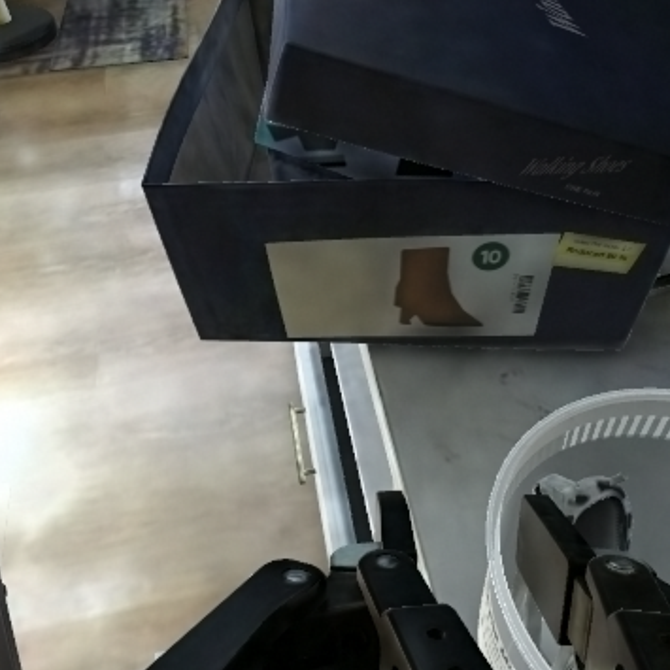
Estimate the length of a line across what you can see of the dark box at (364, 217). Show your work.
Physical size ≈ 30.6 cm
Opposite edges: (162, 120), (624, 343)
Size in the image = sqrt((624 - 162)^2 + (343 - 120)^2) = 513 px
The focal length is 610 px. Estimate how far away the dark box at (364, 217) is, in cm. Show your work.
Distance from the camera = focal length * physical size / size in the image = 610 * 30.6 / 513 = 36.4 cm
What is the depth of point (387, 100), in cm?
24.5
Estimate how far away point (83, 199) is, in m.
1.54
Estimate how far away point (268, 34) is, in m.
0.53
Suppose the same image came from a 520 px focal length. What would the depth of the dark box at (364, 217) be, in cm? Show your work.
Distance from the camera = focal length * physical size / size in the image = 520 * 30.6 / 513 = 31.0 cm
